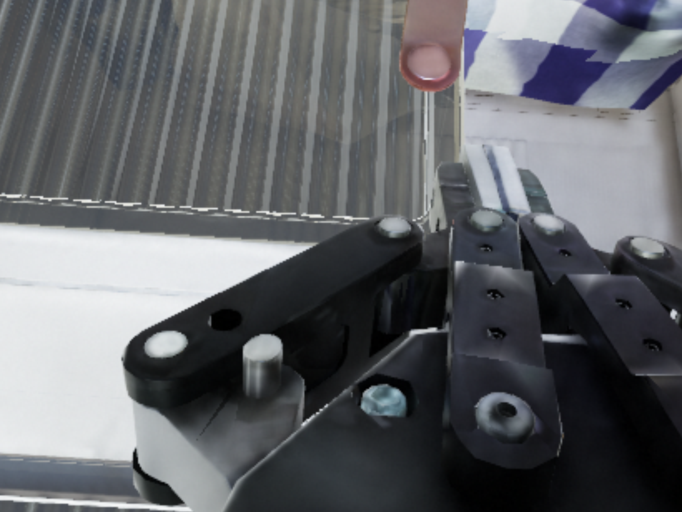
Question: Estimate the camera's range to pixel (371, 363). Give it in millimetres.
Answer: About 123 mm

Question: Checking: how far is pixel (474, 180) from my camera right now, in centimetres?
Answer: About 14.5 cm

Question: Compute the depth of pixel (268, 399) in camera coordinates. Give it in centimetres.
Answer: About 9.3 cm

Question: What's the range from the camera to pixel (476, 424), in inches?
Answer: About 2.9 in

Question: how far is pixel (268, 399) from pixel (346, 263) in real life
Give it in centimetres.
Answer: About 2.8 cm

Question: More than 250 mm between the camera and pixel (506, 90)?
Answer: Yep

